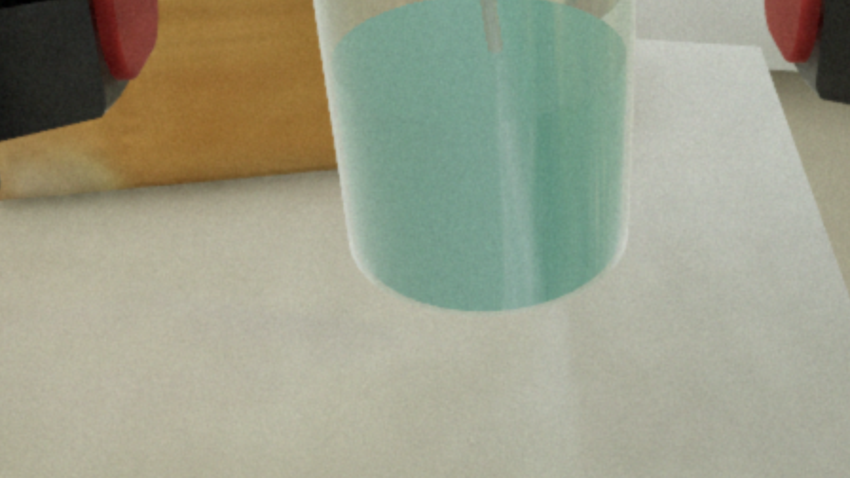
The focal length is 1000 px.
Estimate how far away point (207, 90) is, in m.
0.316
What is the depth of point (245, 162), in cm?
33.3
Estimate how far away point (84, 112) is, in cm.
13.6
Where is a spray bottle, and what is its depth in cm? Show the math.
Position in the image: (443, 38)
Endpoints: (319, 32), (635, 32)
Span in the image = 635 - 319 = 316 px
True span ≈ 5.7 cm
Depth = focal length * true span / span in the image = 1000 * 5.7 / 316 = 18.0 cm
